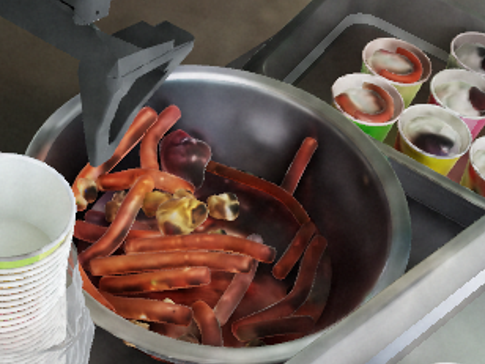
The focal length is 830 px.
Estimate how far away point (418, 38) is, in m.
1.154
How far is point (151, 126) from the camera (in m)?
0.880
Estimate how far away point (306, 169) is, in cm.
91.6
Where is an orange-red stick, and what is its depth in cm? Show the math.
Position in the image: (123, 265)
Endpoints: (90, 263), (253, 261)
Apparent span = √((253 - 90)² + (263 - 261)²) = 163 px
Actual span ≈ 15.1 cm
Depth = focal length × actual span / apparent span = 830 × 15.1 / 163 = 76.9 cm
